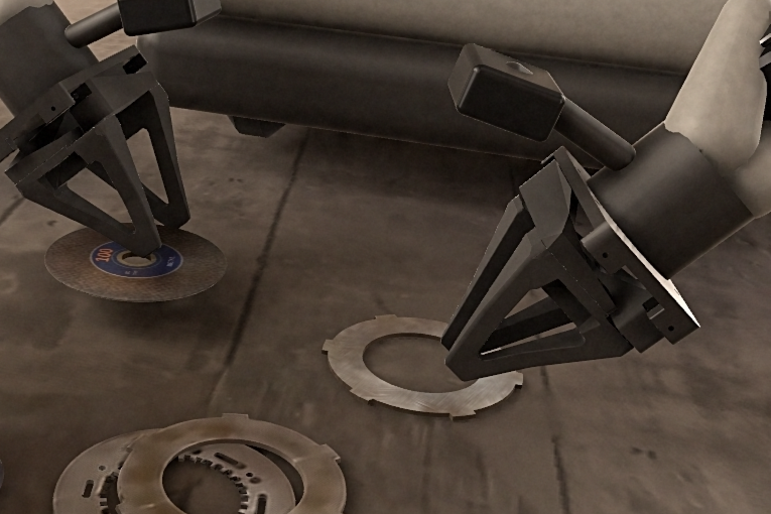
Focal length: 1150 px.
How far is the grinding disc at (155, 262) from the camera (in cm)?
62.6
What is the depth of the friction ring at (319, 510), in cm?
47.9
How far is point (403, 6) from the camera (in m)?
0.744
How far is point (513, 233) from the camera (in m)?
0.533
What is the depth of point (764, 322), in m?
0.662
